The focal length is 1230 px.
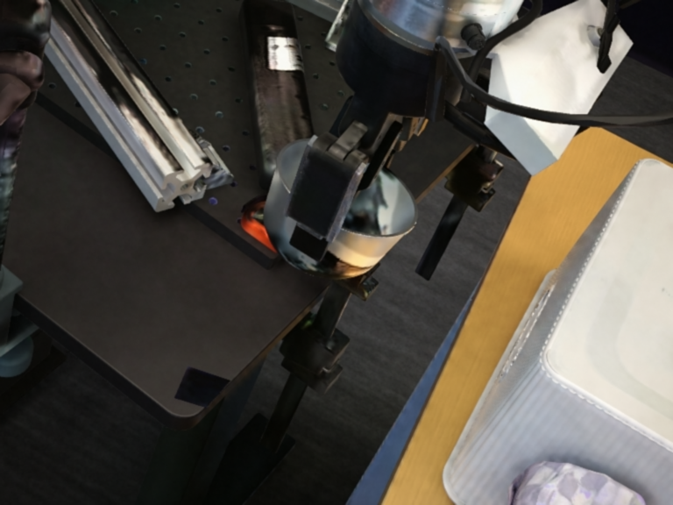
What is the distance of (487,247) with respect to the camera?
2193 millimetres

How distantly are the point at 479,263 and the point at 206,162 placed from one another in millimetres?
1349

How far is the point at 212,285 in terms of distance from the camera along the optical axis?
85.5 centimetres

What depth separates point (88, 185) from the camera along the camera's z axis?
881mm

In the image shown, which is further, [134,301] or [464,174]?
[464,174]

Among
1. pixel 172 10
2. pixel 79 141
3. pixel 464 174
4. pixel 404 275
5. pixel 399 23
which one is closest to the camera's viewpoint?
pixel 399 23

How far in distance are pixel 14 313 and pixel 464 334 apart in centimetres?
37.4

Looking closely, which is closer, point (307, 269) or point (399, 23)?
point (399, 23)

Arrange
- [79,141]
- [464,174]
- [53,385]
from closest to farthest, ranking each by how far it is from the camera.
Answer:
[79,141], [464,174], [53,385]

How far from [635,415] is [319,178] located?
29.1cm

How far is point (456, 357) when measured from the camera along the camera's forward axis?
3.315ft

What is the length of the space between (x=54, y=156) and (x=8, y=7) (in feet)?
0.912

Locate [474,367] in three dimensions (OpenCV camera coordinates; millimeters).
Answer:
(113, 94, 1009)

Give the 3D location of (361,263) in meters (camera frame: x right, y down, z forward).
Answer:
(0.015, 0.007, 0.756)

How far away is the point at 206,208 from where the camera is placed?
88.3 centimetres

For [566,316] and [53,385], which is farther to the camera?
[53,385]

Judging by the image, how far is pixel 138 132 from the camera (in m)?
0.857

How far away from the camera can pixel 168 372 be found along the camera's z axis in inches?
31.41

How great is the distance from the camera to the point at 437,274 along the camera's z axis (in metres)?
2.113

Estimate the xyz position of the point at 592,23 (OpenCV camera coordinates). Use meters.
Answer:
(0.140, -0.125, 0.674)

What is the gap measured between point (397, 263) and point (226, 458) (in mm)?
540

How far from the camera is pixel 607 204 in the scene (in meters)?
0.998

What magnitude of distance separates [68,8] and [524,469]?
48.1 centimetres
